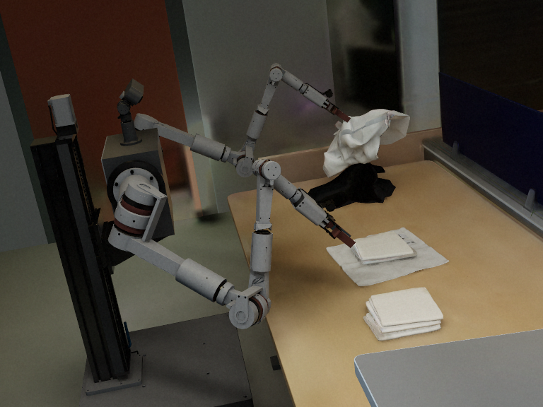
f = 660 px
1. Distance of the folded white towel near 396,310 from the lens?
1.76 m
2. Tell me the distance from the viewpoint to the spot at 140,90.
1.94 m
3. What is the depth value of the spot at 342,116?
2.47 m
4. nearer the camera? the spot at 474,95 or the spot at 255,248
the spot at 255,248
5. For this photo, is the spot at 447,197 or the spot at 92,232 closer to the camera?
the spot at 92,232
